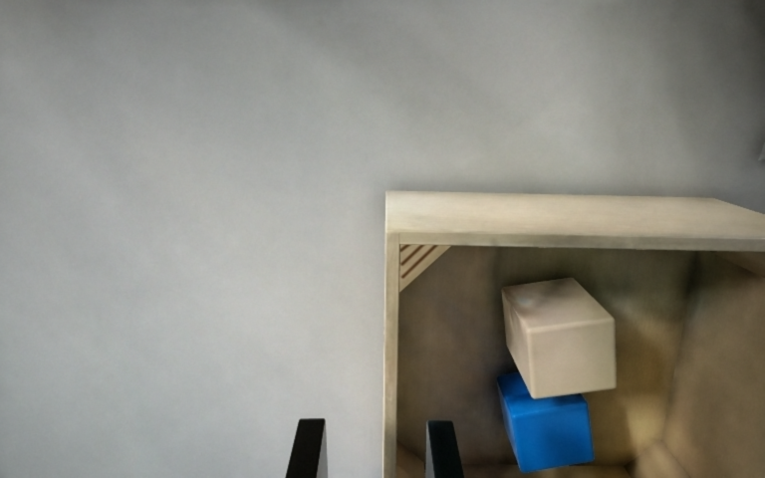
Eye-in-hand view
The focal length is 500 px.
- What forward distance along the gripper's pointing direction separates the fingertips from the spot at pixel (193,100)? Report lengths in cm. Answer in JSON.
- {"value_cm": 8.3}
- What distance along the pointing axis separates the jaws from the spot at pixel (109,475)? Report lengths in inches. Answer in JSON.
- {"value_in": 3.1}
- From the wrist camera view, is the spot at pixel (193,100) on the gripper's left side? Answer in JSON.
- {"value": true}
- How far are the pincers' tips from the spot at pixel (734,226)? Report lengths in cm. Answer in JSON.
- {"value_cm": 12.9}
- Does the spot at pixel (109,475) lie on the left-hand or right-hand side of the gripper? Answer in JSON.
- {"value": "left"}
